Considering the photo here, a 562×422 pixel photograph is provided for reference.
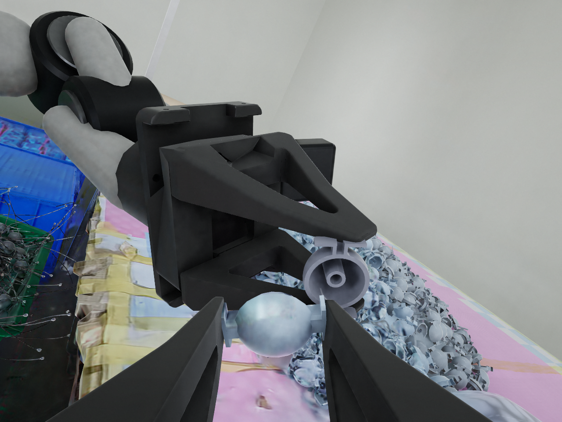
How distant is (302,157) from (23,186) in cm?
143.9

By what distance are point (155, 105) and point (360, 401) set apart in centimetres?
21.8

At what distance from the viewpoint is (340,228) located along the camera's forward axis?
123 millimetres

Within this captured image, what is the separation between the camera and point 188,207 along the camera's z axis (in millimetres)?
155

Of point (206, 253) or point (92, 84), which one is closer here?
point (206, 253)

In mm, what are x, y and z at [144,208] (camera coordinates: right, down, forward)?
(-71, -1, 181)

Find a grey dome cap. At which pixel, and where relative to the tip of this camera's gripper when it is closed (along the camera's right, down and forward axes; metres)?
(330, 271), offset (0.020, -0.011, 0.015)

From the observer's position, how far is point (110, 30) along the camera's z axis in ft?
0.85

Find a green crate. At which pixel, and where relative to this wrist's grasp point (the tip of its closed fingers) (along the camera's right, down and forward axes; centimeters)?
(13, 326), offset (-35.9, 12.2, 35.9)

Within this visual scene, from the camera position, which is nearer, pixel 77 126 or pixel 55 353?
pixel 77 126

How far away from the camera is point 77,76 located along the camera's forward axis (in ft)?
0.70

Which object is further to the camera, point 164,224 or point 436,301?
point 436,301

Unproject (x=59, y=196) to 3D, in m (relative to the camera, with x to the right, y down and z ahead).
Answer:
(-0.829, -0.055, 1.309)

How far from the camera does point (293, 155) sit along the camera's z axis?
16.3 cm

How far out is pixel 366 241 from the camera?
0.51 meters

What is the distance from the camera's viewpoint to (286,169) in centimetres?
16.9

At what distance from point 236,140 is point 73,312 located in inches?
53.64

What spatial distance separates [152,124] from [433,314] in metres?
0.46

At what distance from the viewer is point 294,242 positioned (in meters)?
0.19
